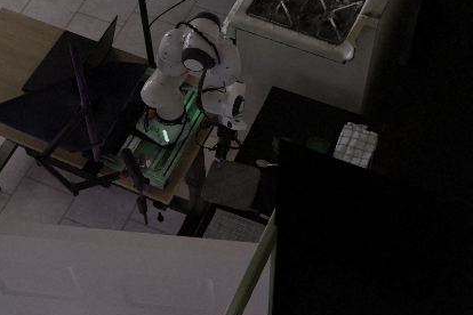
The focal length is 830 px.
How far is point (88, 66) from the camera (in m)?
3.52
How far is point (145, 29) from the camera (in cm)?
348.6
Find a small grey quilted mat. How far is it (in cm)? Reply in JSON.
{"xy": [234, 180], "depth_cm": 333.6}
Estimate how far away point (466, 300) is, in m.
1.58
